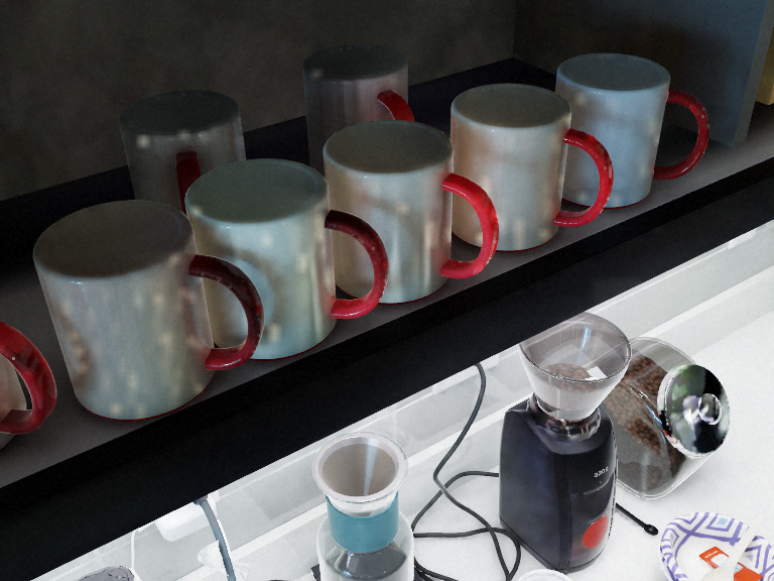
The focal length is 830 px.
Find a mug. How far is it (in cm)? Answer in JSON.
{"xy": [372, 187], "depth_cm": 49.3}
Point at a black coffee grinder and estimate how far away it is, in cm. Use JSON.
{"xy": [563, 439], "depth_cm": 104.8}
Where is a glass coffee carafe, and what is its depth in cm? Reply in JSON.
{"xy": [383, 556], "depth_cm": 102.0}
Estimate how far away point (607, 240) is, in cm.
60.4
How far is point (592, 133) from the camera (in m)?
0.607
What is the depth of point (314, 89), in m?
0.630
